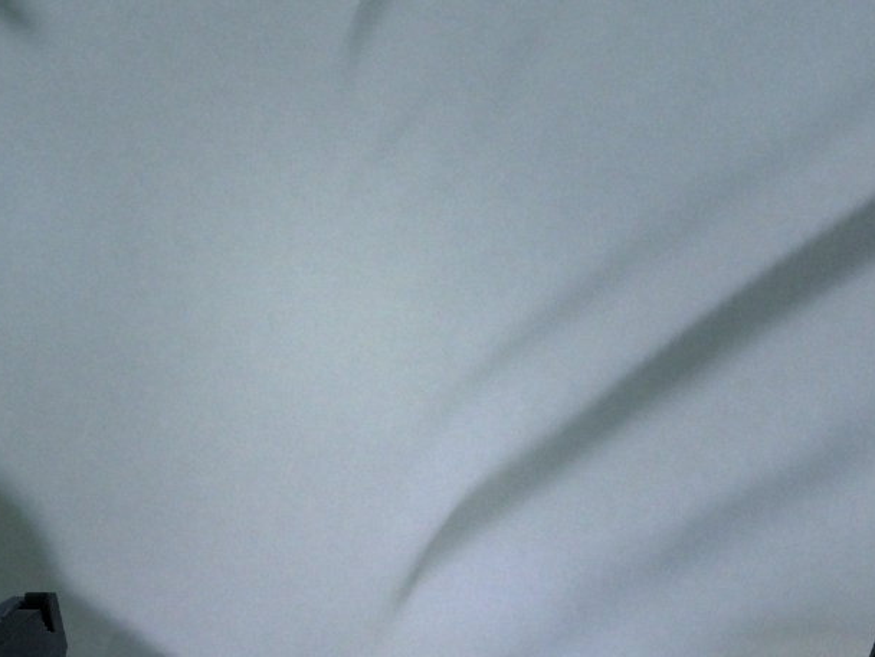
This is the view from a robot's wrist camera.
Question: Looking at this photo, what's the depth of the point at (154, 350)? Round it.
Answer: 36 cm

Question: What's the straight-line gap from fingertip to the point at (298, 183)? Round it.
Answer: 28 cm

Question: What depth would a depth sensor at the camera report for the point at (868, 159)? Round it.
Answer: 31 cm

Question: Relative to the gripper, how far over to the left or right is the point at (154, 350)? Round it.
Answer: left: 11 cm

Question: Is the target, the point at (868, 159), left or right of where the fingers are?
Answer: right

